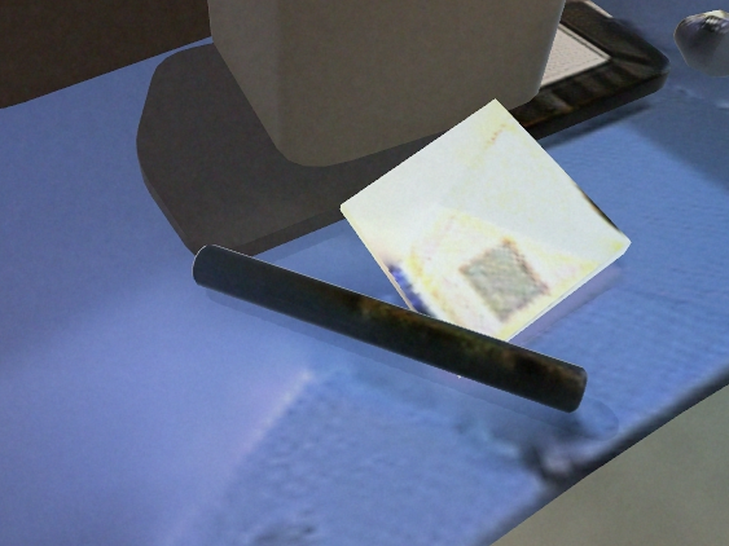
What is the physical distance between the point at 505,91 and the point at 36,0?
195 mm

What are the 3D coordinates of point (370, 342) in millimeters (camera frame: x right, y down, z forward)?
(2, 22, 225)

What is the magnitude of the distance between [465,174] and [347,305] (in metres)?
0.081

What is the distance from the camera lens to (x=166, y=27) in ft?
1.082

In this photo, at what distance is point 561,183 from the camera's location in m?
0.273

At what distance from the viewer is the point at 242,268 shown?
0.762ft

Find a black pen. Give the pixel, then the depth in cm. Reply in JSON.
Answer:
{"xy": [394, 330], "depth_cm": 22.0}

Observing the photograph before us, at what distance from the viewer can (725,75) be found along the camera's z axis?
1.141ft

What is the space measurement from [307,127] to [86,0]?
0.119m

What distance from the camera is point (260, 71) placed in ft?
0.889

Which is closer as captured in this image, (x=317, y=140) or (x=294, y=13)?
(x=294, y=13)

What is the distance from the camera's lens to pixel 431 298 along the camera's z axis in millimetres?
241

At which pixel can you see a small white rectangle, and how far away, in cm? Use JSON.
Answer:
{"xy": [474, 186], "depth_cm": 26.8}

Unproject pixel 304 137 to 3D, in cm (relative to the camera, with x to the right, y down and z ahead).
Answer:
(-2.2, -5.1, 26.5)

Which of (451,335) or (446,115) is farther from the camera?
(446,115)

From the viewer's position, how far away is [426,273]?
0.809 feet

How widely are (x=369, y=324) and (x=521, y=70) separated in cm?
14.0

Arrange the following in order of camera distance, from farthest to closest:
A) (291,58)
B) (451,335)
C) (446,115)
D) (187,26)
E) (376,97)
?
(187,26)
(446,115)
(376,97)
(291,58)
(451,335)

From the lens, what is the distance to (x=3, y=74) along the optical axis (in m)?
0.292
